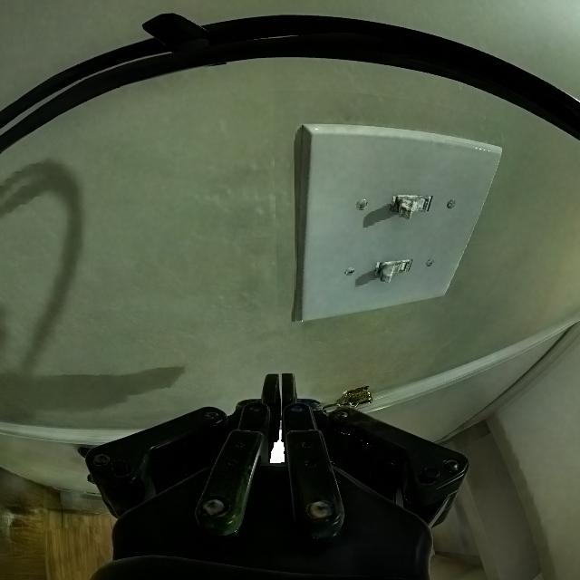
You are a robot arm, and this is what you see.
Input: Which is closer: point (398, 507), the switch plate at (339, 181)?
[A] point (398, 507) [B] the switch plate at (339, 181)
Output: [A] point (398, 507)
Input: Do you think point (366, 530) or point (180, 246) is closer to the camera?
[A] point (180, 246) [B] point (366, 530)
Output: [B] point (366, 530)
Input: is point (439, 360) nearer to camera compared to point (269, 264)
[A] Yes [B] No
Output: [B] No
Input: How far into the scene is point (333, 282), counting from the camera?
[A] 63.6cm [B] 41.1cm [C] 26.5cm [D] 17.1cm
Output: [D] 17.1cm
